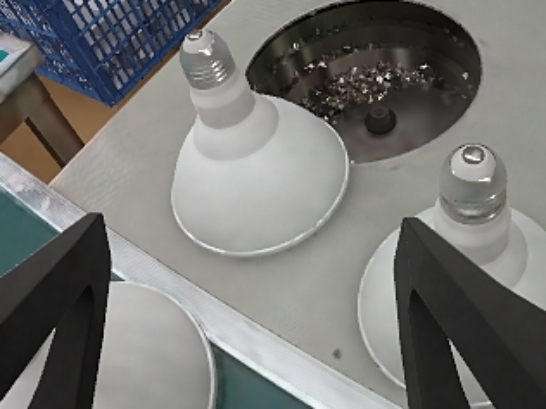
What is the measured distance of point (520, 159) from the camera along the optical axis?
13.78 inches

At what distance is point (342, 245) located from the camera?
13.74 inches

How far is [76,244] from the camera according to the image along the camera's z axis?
9.8cm

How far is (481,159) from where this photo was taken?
0.209 metres

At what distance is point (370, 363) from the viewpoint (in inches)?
11.94

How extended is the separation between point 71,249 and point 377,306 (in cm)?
21.9

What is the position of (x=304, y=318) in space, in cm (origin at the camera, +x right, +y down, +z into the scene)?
(1.8, 6.3, 32.8)

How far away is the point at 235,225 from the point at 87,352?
24.6 centimetres

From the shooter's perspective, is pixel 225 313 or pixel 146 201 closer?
pixel 225 313

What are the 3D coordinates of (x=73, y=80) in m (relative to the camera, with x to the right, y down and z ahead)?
(-0.611, -0.376, 1.745)

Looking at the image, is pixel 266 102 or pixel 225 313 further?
pixel 266 102

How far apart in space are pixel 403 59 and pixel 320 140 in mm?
210

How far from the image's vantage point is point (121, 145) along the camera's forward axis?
1.474 feet

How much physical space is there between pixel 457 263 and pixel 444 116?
416 mm

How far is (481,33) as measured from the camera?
0.422 m

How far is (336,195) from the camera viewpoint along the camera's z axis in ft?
1.191
